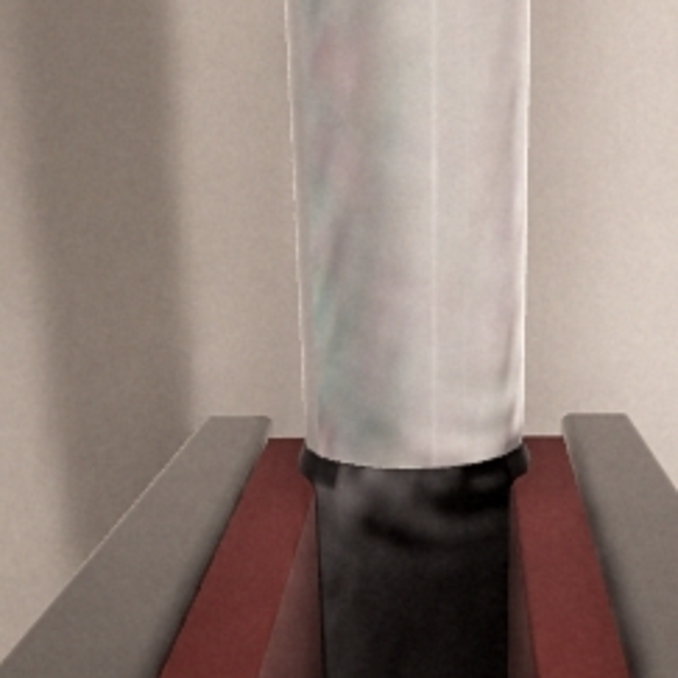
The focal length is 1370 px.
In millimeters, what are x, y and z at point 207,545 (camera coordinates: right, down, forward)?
(-5, 8, 53)

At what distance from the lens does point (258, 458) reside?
0.214 feet

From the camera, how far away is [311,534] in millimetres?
60

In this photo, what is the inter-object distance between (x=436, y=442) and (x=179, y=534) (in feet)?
0.040

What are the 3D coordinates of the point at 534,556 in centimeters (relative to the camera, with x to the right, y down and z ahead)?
(0.7, 0.8, 5.2)

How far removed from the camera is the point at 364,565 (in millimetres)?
60

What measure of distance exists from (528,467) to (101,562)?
2.1 cm

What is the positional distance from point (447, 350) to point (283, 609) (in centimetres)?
1.4

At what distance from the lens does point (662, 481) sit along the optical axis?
0.058 metres

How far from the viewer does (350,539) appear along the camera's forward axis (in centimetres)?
6.1

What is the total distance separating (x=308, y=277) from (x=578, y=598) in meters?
0.020

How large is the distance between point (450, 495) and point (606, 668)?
0.058 feet

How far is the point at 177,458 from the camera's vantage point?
0.063 m

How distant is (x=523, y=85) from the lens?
0.059 meters

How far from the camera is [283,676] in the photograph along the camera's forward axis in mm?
49

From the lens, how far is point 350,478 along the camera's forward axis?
2.37 inches

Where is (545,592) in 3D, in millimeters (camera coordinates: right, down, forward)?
(7, 9, 48)
